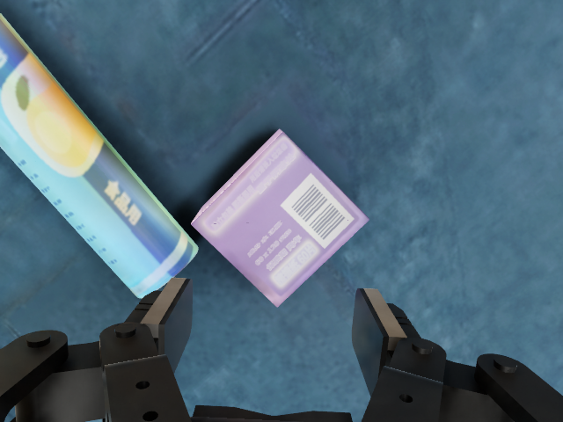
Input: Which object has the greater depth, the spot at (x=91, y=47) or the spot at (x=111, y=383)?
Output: the spot at (x=91, y=47)
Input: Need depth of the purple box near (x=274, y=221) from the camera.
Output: 228 millimetres
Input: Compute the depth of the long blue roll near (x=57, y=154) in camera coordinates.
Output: 215 millimetres
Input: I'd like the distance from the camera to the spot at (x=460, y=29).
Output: 252 millimetres
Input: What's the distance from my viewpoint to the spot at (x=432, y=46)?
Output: 254 millimetres
